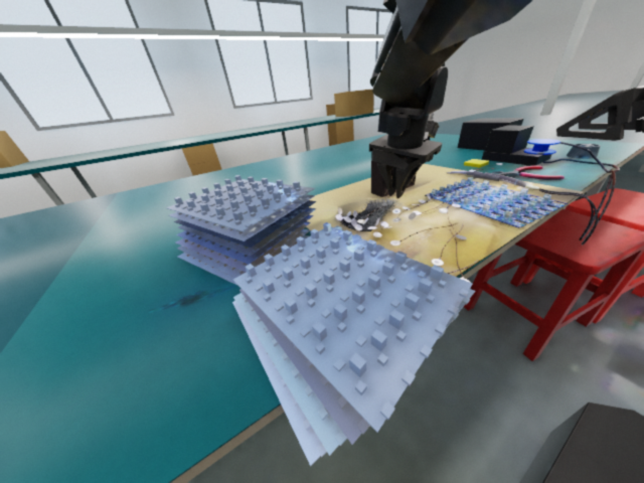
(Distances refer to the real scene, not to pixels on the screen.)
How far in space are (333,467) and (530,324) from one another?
1.025 m

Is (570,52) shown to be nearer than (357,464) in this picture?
No

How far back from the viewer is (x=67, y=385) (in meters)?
0.217

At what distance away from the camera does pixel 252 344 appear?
0.768 ft

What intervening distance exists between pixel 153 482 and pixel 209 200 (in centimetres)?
32.1

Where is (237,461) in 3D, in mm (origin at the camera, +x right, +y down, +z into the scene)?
(-273, 715, 705)

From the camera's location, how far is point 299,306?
0.663 feet

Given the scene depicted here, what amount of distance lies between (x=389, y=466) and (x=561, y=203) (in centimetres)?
83.2

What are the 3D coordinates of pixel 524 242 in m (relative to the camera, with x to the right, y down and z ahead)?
(0.728, 0.002, 0.780)

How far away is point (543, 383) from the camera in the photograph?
31.37 inches

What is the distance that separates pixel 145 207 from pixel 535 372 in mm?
1488

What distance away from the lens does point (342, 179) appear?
2.253 feet

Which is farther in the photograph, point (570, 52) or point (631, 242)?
point (570, 52)

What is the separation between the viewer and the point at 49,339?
0.268 metres

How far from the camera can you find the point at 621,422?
1.686ft

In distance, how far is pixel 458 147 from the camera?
87.4 cm

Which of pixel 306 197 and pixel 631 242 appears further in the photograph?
pixel 631 242
